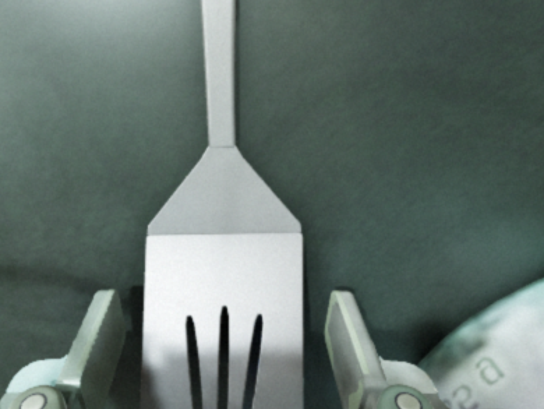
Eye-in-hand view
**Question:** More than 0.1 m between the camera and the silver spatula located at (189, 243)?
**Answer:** Yes

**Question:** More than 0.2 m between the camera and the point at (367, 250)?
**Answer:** No

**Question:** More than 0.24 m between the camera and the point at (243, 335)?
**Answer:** No

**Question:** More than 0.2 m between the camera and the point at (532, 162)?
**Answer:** No

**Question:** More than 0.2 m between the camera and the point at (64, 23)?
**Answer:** No

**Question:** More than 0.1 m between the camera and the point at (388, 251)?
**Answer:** Yes

